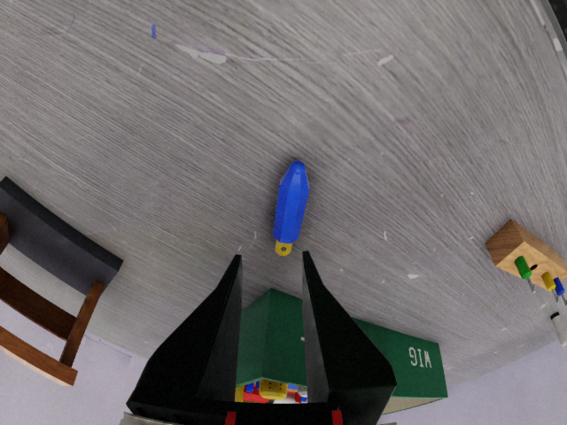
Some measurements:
[request] If I'm looking through this camera, how far away is the green cylindrical peg at <524, 268>?
1: 81 mm
2: 167 mm
3: 343 mm
[reply] 2
[request] Depth check: is the blue tapered cylinder at <288, 206> in front of the stool at <101, 265> from the camera's point of view?
1: Yes
2: No
[reply] 1
[request] distance from camera to the point at <216, 269>?
1: 347 mm
2: 245 mm
[reply] 2
[request] As seen in the photo, which lies farther from the camera: the white cylinder at <555, 320> or the point at <243, 408>?
1: the point at <243, 408>
2: the white cylinder at <555, 320>
[reply] 2
[request] ok so the point at <68, 141> and the point at <255, 52>, which one is further away from the camera in this shot
1: the point at <255, 52>
2: the point at <68, 141>
[reply] 2
[request] Which is closer to where the photo was taken from, the point at <341, 374> or the point at <124, 31>?
1: the point at <341, 374>
2: the point at <124, 31>
[reply] 1
[request] The blue tapered cylinder at <288, 206> and the stool at <101, 265>: distance?
1: 196 mm
2: 131 mm
[reply] 1
